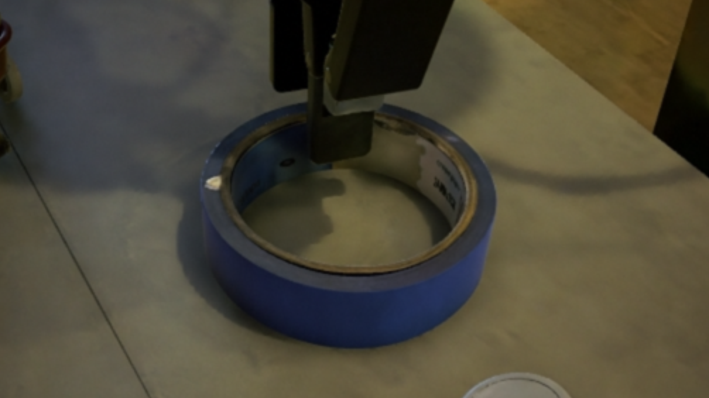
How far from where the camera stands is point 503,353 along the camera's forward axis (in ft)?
1.054

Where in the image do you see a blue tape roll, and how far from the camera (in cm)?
[256, 288], 31.4 cm

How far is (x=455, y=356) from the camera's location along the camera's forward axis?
31.9 cm

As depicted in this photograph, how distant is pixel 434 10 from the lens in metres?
0.279

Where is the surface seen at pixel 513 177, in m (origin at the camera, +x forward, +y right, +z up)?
(0.386, 0.058, 0.008)

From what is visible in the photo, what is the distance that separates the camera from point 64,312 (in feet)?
1.055

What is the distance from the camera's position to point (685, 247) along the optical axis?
1.192ft

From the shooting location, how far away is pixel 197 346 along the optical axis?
0.315 metres

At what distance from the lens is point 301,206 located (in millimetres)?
366

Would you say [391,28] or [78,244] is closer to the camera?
[391,28]

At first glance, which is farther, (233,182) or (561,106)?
(561,106)

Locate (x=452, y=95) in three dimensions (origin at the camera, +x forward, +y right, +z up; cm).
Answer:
(42.3, 3.9, 4.2)

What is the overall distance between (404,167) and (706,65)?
1.789 feet

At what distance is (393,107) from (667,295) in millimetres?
112

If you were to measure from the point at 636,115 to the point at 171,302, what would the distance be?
1.508m

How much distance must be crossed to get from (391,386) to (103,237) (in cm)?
11.0

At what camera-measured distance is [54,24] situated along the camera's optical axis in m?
0.443
